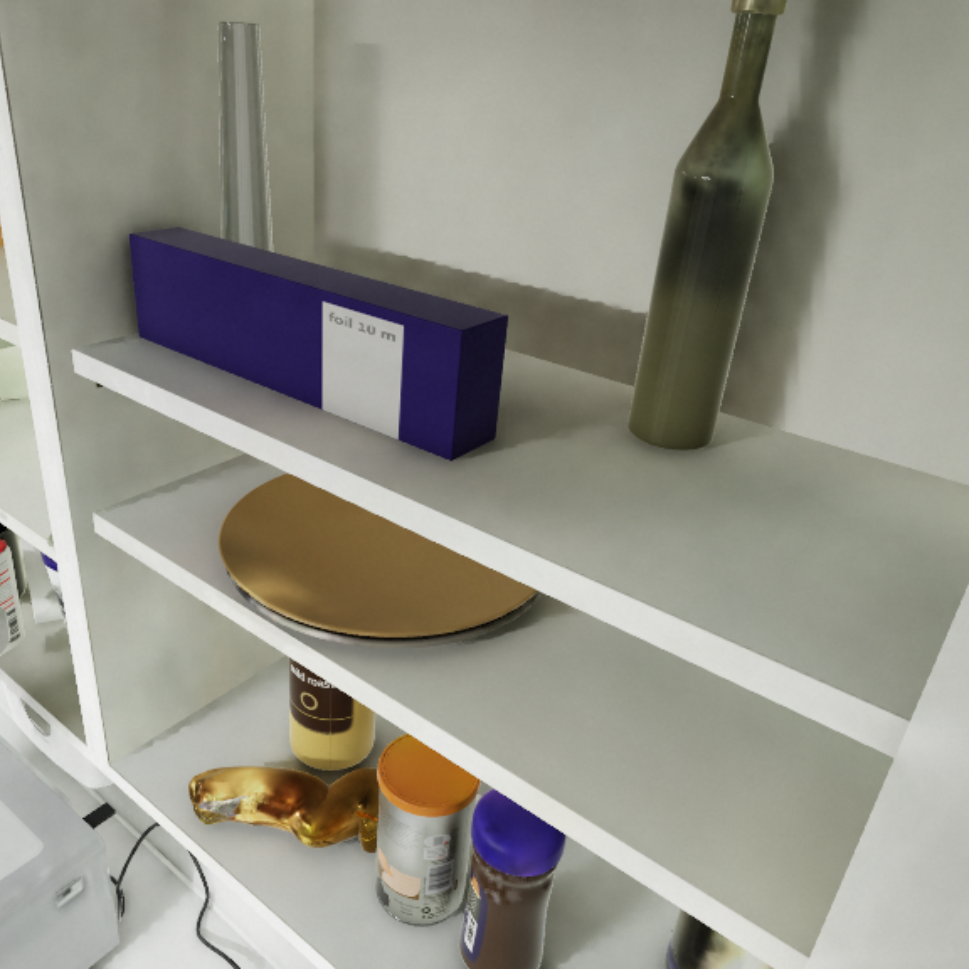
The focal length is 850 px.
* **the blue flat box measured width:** 3 inches
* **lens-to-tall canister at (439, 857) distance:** 24 inches
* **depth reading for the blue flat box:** 22 inches
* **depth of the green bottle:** 17 inches
